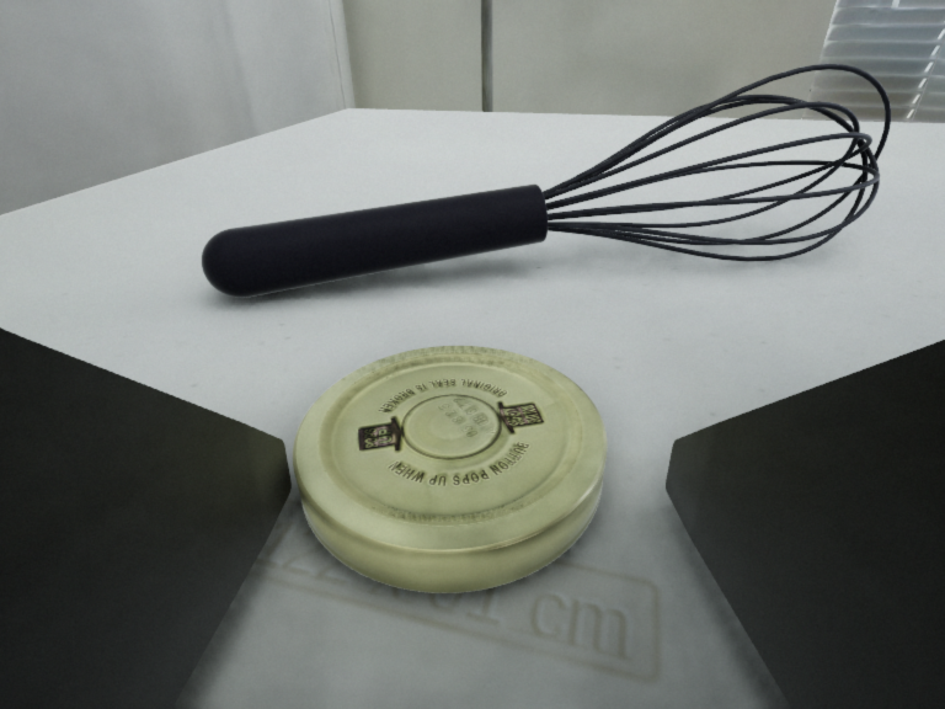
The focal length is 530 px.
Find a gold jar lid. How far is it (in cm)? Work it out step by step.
Pixel: (418, 475)
Edge pixels: (294, 469), (604, 469)
Size in pixels = 604 - 294 = 310 px
Actual size ~ 5.9 cm
Distance from the camera = focal length * actual size / size in pixels = 530 * 5.9 / 310 = 10.1 cm
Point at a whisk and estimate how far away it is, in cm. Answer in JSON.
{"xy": [305, 256], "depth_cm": 17.9}
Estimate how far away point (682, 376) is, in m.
0.146
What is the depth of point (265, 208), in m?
0.284
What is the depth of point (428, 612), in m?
0.089
